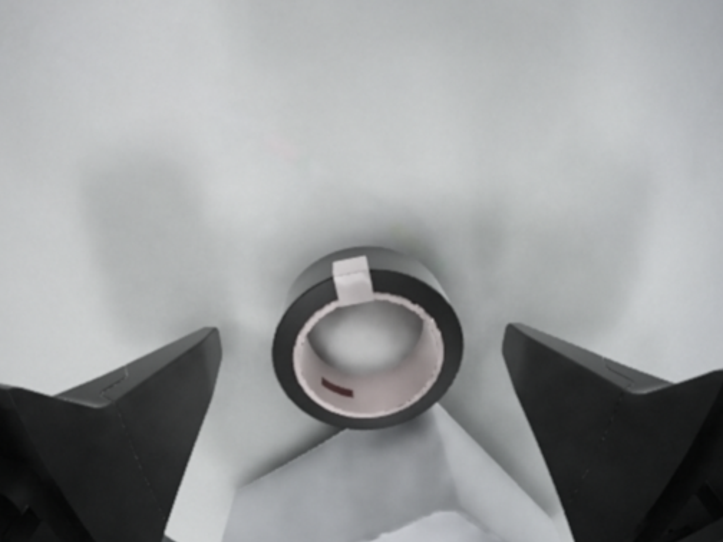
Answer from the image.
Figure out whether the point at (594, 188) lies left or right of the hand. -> right
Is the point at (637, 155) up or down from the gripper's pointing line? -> up
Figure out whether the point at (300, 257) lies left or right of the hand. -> left
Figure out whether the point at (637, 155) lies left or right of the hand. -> right
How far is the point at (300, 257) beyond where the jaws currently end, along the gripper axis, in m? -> about 0.012 meters
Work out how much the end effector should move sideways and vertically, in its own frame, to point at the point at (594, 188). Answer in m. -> 0.075 meters right; 0.049 meters up
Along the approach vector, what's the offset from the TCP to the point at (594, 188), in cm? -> about 1.1 centimeters
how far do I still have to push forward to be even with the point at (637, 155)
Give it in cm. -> about 1.0 centimeters
